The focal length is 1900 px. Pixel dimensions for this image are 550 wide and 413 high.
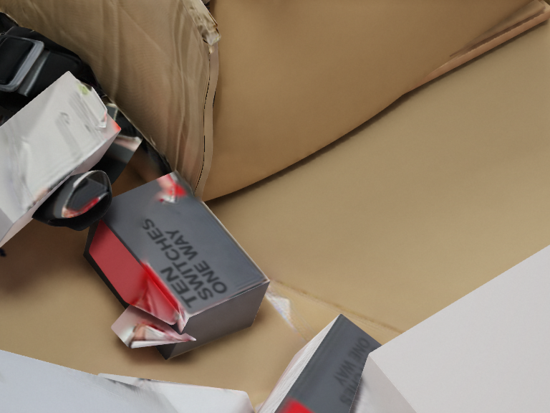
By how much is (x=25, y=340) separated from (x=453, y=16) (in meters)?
0.340

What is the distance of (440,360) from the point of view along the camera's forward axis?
839mm

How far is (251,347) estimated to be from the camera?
1.030m

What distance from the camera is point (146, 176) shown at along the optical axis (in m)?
1.088

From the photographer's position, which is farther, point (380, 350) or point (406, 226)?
point (406, 226)

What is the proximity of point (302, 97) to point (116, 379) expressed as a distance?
7.85 inches

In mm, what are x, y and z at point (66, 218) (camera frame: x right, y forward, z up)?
(-109, 990, -6)

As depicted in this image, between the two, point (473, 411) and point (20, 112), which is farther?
point (20, 112)

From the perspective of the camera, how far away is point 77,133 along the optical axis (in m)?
0.998

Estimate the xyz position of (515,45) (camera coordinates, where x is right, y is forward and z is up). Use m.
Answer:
(0.156, 1.231, 0.104)

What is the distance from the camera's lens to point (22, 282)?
3.384 feet

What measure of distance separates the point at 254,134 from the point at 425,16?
0.141m

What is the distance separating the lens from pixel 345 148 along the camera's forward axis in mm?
1142

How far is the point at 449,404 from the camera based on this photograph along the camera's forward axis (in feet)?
2.703

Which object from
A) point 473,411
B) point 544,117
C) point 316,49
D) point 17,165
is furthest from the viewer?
point 544,117

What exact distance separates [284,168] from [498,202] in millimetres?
130

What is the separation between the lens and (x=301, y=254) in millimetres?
1080

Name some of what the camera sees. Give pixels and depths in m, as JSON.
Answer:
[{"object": "grey red carton", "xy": [168, 259], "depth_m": 1.002}, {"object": "white small carton", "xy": [6, 174], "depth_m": 0.958}]
